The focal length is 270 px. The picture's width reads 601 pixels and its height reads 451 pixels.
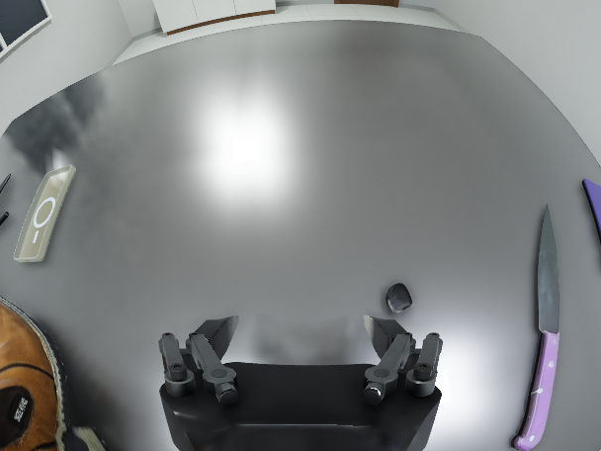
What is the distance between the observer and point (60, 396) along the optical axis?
136 millimetres

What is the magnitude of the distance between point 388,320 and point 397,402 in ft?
0.266

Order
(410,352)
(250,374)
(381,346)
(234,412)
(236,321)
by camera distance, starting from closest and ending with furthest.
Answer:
(234,412), (250,374), (410,352), (381,346), (236,321)

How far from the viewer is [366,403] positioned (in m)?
0.068

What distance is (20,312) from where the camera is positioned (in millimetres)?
174

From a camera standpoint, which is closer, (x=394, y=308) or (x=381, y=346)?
(x=381, y=346)

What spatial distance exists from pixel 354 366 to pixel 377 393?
2.6cm

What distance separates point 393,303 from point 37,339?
1.149 ft

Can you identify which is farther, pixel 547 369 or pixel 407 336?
pixel 547 369

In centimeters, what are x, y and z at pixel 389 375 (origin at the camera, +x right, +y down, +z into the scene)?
(2.8, 4.7, 7.3)

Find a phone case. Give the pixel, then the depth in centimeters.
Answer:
(50, 207), 27.5 centimeters

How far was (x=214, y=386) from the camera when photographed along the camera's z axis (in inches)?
2.70

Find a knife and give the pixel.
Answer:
(540, 402)

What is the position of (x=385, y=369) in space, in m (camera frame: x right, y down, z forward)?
(0.028, 0.047, 0.076)

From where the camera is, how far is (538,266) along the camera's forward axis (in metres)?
0.198

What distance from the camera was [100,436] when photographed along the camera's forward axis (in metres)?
0.140

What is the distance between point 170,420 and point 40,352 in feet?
0.777

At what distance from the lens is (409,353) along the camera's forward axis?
107 mm

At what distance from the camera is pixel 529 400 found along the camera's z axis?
138 mm
